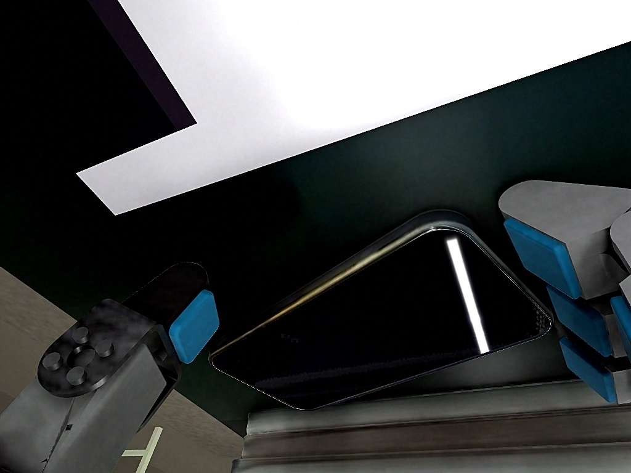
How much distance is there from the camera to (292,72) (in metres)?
0.10

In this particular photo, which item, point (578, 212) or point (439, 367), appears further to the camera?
point (439, 367)

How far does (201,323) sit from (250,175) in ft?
0.17

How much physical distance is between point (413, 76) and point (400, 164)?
1.07 inches

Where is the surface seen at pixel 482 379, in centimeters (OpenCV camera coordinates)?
(9.0, 7.7, 19.0)

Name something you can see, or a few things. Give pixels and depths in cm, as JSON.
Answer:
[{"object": "tray", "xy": [395, 408], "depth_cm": 20.8}, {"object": "black smartphone", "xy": [360, 323], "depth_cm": 15.1}, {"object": "black flat panel", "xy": [143, 68], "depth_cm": 9.8}]

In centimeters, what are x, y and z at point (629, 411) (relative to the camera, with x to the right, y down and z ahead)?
(14.2, 7.9, 15.9)

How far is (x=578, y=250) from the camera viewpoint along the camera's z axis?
0.09m

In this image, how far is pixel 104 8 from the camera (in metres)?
0.09

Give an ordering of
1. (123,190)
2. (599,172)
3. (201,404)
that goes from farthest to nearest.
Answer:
(201,404), (123,190), (599,172)

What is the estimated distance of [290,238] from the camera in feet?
0.45

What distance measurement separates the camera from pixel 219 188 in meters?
0.13

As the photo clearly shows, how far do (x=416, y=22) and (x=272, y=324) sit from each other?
0.13 metres

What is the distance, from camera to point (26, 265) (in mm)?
172

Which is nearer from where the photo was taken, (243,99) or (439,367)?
(243,99)

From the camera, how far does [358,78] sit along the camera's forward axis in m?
0.09

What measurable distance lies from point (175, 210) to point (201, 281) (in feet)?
0.12

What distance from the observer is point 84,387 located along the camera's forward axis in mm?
83
